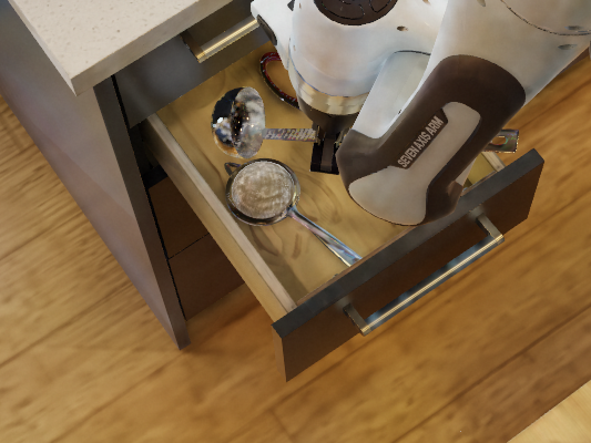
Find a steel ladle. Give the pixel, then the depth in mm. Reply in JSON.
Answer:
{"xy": [232, 129], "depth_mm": 1538}

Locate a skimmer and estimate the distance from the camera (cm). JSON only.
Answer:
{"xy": [252, 182], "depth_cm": 164.8}

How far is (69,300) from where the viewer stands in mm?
2268

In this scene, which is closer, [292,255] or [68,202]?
[292,255]

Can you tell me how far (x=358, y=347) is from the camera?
2231mm

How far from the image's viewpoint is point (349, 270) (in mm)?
1539

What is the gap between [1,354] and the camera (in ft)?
7.352

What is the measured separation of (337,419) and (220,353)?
191 mm

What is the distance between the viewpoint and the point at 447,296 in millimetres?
2255

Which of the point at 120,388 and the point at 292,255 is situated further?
the point at 120,388

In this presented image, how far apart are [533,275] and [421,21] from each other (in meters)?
1.142

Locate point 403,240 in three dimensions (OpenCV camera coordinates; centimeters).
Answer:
(10.3, 1.9, 151.9)

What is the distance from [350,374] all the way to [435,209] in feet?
3.487

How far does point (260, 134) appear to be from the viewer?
5.046 feet

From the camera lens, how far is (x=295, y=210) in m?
1.653

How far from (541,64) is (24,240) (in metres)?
1.416

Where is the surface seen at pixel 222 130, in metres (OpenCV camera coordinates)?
(-0.069, -0.086, 1.484)

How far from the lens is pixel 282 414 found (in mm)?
2199

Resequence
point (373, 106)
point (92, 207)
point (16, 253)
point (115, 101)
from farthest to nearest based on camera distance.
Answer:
point (16, 253)
point (92, 207)
point (115, 101)
point (373, 106)
